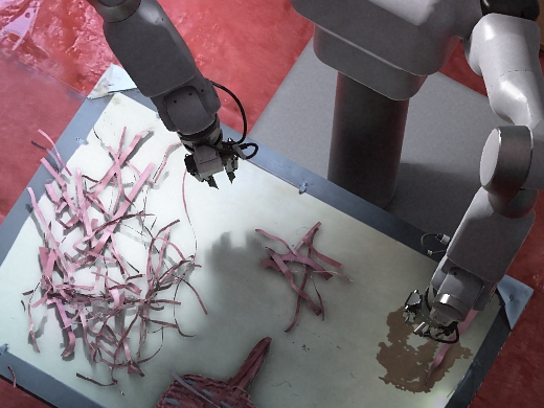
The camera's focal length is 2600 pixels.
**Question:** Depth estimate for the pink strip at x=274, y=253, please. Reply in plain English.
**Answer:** Roughly 14.9 ft.

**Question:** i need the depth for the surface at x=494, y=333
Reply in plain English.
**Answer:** 14.8 ft or so.

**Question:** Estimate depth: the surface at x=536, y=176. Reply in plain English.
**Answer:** Depth: 12.4 ft.

